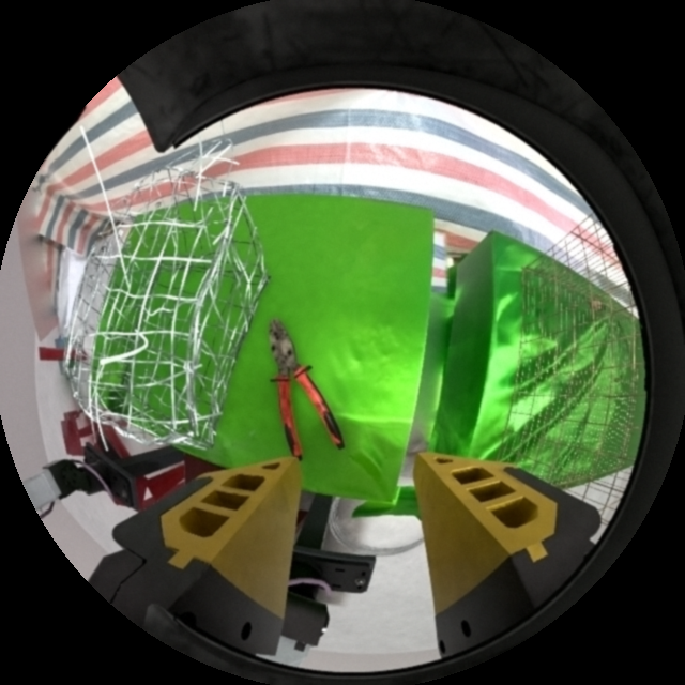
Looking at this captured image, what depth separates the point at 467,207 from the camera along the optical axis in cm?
48.5

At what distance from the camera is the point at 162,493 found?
18.68 inches

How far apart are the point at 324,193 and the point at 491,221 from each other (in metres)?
0.447

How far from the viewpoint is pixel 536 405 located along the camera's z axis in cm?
25.9

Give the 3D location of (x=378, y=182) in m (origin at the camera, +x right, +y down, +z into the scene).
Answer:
(0.088, -0.391, 0.495)

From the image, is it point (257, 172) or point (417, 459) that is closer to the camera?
point (417, 459)

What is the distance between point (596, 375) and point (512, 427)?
22.9 centimetres

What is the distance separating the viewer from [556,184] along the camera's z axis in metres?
0.404

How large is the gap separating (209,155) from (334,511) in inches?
47.15

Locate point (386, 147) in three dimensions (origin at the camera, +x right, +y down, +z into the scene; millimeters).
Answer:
(107, -472, 442)

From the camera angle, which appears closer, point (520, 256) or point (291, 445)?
point (291, 445)

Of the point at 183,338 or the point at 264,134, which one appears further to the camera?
the point at 264,134

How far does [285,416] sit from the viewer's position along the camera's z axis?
0.871 ft

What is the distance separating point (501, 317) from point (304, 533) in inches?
18.41

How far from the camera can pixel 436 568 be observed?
48 mm

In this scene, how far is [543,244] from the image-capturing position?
1.602ft

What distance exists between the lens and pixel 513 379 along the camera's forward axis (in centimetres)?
26.9
